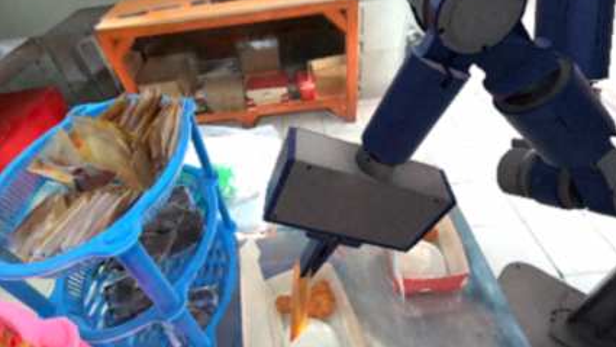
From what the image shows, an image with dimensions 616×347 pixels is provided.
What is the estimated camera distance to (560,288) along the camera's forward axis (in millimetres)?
1072

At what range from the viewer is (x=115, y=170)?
38.1 cm

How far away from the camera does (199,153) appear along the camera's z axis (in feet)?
1.650

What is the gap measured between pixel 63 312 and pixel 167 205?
185mm

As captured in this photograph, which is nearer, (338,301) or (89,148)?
(89,148)

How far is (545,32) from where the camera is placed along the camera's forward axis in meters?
0.351

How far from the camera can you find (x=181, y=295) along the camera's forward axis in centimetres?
39.2

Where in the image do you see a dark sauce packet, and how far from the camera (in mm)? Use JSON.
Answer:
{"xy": [190, 221], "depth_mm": 491}

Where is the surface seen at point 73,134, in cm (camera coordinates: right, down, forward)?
(-31.5, -5.3, 43.2)

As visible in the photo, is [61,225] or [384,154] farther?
[61,225]

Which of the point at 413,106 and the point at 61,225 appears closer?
the point at 413,106

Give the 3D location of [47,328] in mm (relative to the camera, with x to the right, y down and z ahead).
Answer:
(-183, 108, 227)

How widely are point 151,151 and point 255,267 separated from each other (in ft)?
0.822

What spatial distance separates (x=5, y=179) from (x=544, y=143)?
0.545m

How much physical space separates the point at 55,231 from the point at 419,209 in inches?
13.19

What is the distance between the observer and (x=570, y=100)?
0.250 m

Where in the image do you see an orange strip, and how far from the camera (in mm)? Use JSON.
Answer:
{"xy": [300, 292], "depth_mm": 392}

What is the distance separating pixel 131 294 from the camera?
1.385 ft

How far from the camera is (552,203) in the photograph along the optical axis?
15.03 inches
